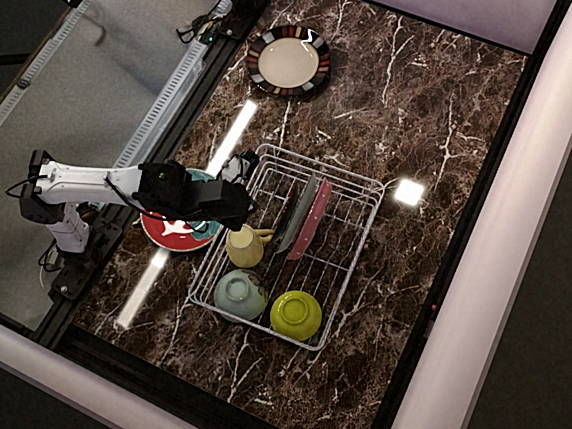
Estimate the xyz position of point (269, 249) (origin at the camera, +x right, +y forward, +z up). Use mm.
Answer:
(-39, 1495, -83)

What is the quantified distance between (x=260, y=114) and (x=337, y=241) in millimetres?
400

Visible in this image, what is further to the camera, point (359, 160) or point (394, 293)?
point (359, 160)

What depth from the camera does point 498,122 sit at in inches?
62.32

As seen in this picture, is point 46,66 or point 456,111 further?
point 46,66

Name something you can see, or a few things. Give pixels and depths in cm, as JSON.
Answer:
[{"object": "pale green container", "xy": [244, 299], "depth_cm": 136.8}, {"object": "white wire dish rack", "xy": [258, 327], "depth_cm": 130.5}, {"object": "pale green plate", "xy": [293, 225], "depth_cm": 132.3}, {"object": "yellow mug", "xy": [244, 245], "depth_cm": 136.7}, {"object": "lime green container", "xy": [296, 314], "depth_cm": 135.6}, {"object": "black rimmed plate", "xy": [296, 57], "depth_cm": 169.2}]

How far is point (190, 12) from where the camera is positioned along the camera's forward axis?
5.837ft

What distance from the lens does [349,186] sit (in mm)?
1543

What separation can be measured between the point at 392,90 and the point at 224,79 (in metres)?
0.443

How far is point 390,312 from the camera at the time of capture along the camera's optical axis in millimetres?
1418

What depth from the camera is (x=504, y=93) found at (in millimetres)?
1614

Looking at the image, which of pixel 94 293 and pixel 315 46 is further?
pixel 315 46

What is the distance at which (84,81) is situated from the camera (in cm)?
171.3

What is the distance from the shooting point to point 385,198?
5.003 feet

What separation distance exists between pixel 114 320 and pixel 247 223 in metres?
0.376

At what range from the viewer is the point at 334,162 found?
157.2 cm

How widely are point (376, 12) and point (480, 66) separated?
0.321 meters

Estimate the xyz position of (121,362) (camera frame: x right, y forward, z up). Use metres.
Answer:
(-0.379, 1.468, -0.340)
